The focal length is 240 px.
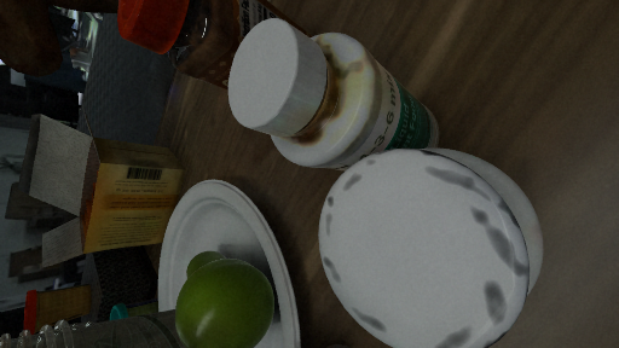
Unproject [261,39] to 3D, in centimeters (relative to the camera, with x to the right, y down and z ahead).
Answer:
(-1.2, -3.3, 5.9)

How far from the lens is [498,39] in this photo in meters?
0.11

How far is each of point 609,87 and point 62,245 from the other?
444 millimetres

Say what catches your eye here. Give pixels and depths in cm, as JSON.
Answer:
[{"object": "green pear", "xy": [227, 307], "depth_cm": 13.9}, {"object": "yellow open carton box", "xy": [57, 149], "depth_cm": 28.5}]

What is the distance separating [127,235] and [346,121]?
32.7 cm

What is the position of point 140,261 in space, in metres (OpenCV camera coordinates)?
(-0.239, 0.124, 0.344)

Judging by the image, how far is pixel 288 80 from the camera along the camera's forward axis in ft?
0.17

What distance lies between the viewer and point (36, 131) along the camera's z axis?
0.28m

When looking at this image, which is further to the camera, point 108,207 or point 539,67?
point 108,207

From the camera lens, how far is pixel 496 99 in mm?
107

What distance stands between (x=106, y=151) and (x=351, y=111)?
29.8 centimetres

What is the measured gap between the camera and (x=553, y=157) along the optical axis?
3.72 inches

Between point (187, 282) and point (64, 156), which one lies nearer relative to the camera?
point (187, 282)

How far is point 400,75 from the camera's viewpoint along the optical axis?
0.13 metres

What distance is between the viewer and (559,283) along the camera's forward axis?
0.09 m

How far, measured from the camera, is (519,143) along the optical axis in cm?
10.1

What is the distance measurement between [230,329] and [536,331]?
5.59 inches

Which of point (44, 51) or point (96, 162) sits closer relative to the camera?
point (44, 51)
